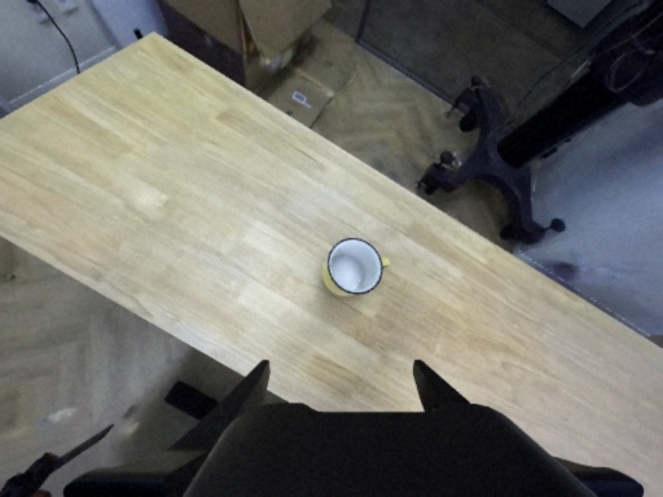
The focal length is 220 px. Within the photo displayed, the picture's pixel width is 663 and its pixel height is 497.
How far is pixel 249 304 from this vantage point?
0.394 m

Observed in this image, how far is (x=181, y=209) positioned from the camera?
41.8 centimetres

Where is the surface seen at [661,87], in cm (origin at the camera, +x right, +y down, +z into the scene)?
(117.2, -57.3, 78.6)

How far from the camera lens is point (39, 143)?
0.399 m

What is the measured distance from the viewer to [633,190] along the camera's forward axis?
103.3cm

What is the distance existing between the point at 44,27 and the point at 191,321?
165.8 centimetres

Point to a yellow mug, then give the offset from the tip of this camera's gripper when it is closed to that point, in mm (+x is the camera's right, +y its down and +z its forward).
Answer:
[345, 268], offset (21, -32, 307)

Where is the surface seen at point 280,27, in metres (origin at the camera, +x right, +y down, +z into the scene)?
(-0.265, -1.145, 1.146)

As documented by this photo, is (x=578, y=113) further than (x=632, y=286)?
No

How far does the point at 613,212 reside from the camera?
1060mm

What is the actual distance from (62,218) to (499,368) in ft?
2.824

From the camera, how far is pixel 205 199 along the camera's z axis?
1.421 ft

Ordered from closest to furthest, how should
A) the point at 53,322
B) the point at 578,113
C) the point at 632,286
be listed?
the point at 53,322, the point at 578,113, the point at 632,286

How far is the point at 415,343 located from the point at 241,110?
637mm

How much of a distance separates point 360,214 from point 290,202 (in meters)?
0.157

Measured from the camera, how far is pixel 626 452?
1.529 feet

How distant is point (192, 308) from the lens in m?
0.373

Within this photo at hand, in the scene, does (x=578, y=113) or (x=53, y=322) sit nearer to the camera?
(x=53, y=322)
